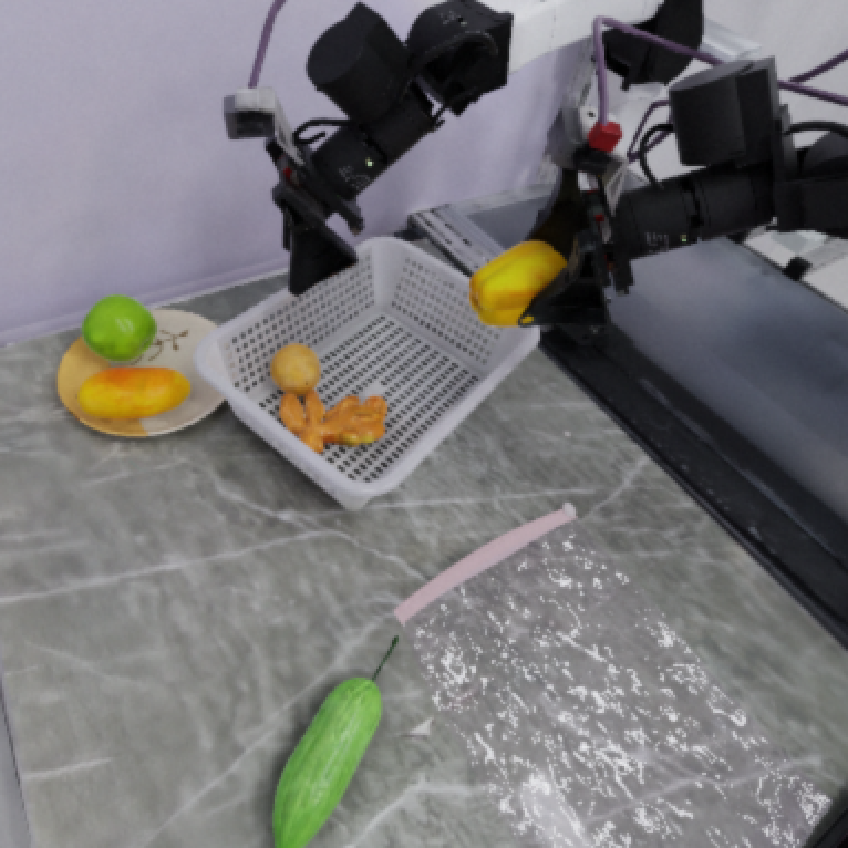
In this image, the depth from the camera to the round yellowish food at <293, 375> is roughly 0.706 m.
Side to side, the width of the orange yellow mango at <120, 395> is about 0.055 m.
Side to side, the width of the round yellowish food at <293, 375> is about 0.058 m.
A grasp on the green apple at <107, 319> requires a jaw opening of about 0.077 m.
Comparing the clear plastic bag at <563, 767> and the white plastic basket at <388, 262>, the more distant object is the white plastic basket.
